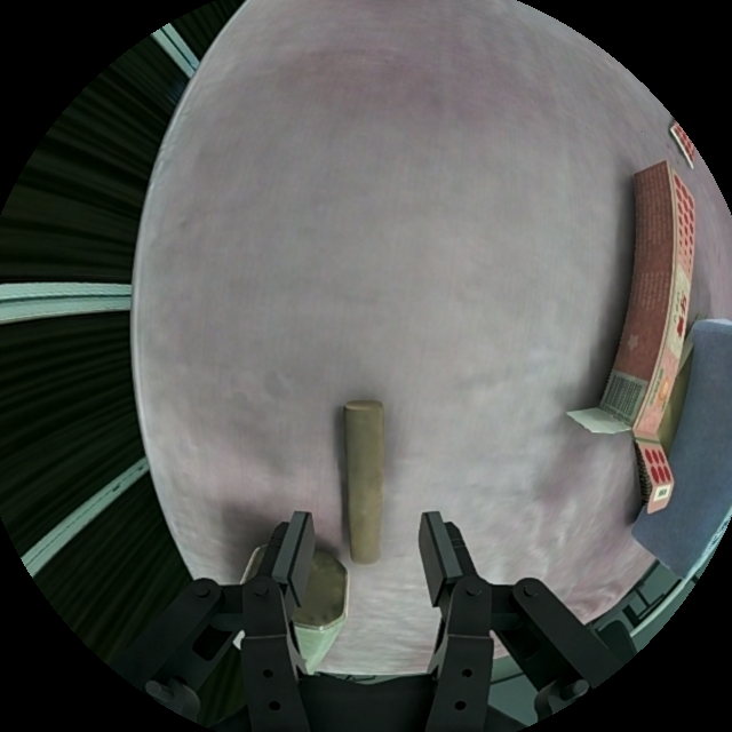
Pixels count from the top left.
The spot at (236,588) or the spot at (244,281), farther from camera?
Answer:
spot at (244,281)
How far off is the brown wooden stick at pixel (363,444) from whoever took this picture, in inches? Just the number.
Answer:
4.4
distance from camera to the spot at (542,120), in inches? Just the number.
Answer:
3.5
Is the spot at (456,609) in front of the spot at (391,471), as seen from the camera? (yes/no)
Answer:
Yes
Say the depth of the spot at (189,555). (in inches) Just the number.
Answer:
5.9
